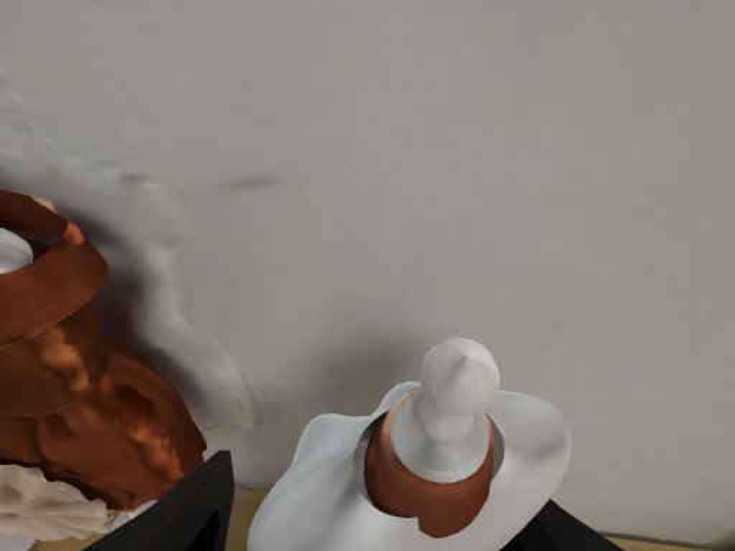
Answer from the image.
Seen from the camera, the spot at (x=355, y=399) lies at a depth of 9 inches.
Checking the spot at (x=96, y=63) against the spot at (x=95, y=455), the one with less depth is the spot at (x=96, y=63).
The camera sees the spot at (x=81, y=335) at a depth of 6 inches.
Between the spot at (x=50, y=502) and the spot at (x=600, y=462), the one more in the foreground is the spot at (x=50, y=502).
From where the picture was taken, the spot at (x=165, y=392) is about 8 inches away.
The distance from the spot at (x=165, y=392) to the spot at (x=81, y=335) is 2 inches.
